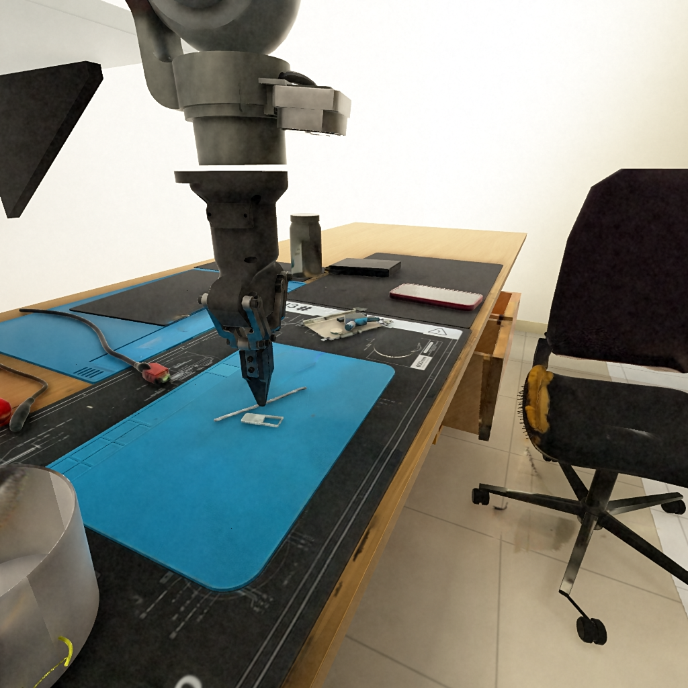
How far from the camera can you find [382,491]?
0.947 feet

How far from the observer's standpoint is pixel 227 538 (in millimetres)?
248

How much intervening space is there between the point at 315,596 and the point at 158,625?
8.1 centimetres

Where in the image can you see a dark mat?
[147, 302]

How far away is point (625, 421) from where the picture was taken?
3.298ft

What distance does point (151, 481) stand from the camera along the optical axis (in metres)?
0.293

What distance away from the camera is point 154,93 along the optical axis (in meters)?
0.264

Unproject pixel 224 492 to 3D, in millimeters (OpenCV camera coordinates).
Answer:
(-86, 106, 283)

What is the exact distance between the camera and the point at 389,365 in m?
0.467

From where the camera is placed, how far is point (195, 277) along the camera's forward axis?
2.743 ft

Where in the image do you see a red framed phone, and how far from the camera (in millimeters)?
(437, 296), 692 millimeters

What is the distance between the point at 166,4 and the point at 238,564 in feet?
1.071

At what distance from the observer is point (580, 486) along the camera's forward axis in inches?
51.13

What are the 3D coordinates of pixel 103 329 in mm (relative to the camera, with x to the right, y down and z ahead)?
(-346, -21, 571)

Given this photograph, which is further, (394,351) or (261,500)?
(394,351)

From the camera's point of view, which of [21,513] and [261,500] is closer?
[21,513]

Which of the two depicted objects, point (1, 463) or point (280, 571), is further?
point (1, 463)

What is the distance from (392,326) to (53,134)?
528 mm

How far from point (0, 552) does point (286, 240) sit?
1.193 metres
